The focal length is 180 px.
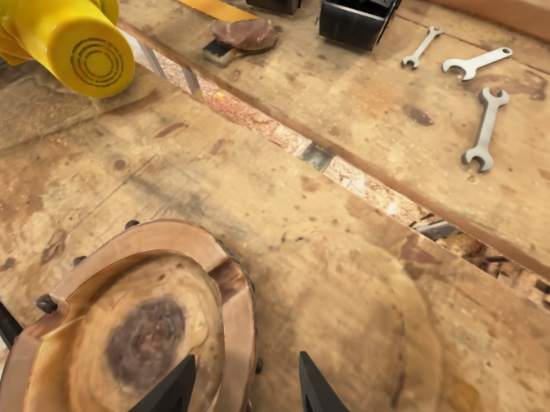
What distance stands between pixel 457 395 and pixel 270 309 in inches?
6.07

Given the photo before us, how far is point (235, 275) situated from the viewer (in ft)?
0.405

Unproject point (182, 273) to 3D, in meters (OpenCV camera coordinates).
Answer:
(-0.070, 0.051, 0.131)

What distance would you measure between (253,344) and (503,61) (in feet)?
1.570

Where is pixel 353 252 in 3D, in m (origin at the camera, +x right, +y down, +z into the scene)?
(0.073, 0.045, 0.178)

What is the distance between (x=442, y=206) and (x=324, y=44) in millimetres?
278

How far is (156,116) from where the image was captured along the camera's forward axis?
22.5cm

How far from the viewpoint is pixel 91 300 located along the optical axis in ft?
0.398

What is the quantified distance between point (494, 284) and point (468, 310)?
0.037m

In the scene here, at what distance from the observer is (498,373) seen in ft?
0.494

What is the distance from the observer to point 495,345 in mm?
158

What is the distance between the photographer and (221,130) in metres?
0.222

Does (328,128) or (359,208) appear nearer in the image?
(359,208)

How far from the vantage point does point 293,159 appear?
212 millimetres

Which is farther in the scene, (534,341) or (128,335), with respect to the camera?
(534,341)

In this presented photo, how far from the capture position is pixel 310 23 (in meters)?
0.305

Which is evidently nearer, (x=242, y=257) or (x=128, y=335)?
(x=128, y=335)
